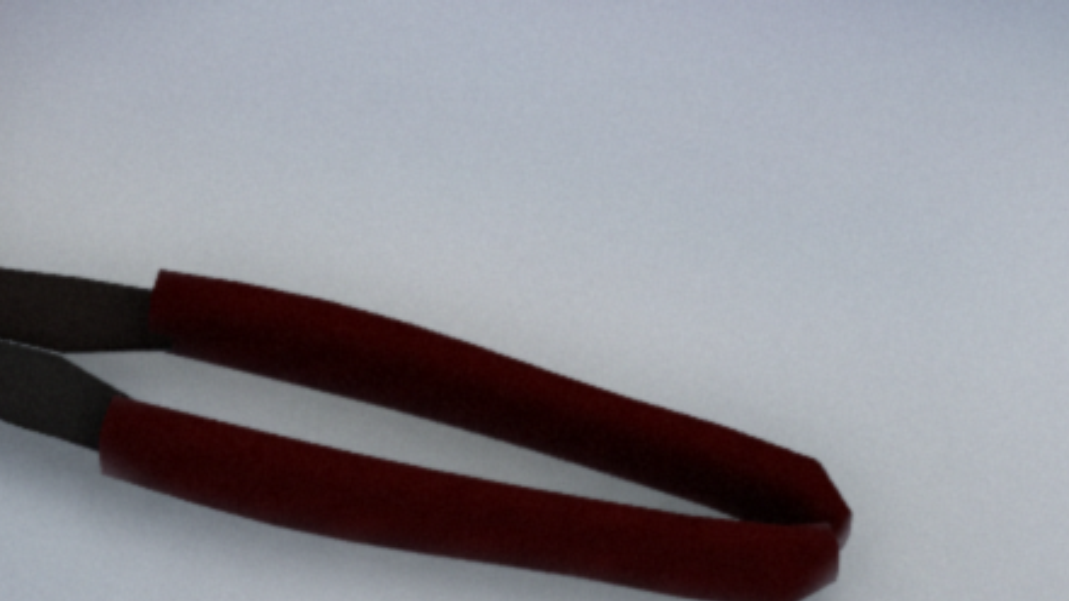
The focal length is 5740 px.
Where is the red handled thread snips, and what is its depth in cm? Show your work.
Pixel: (289, 495)
Endpoints: (280, 527), (336, 303)
Size in pixels = sqrt((336 - 280)**2 + (527 - 303)**2) = 231 px
Real size ~ 2.3 cm
Distance from the camera = focal length * real size / size in pixels = 5740 * 2.3 / 231 = 57.2 cm
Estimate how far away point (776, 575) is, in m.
0.543
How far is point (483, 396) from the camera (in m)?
0.553
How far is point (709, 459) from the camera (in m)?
0.549
